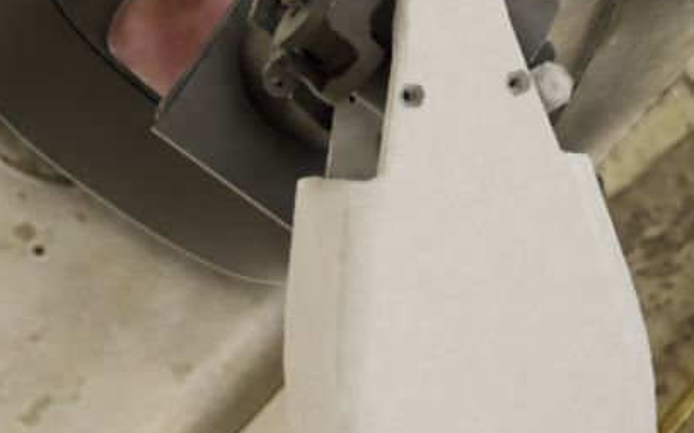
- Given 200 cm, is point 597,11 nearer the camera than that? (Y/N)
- Y
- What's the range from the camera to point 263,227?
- 121.4 cm
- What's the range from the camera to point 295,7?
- 92.9 cm
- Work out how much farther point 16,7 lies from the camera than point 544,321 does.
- 29.7 cm
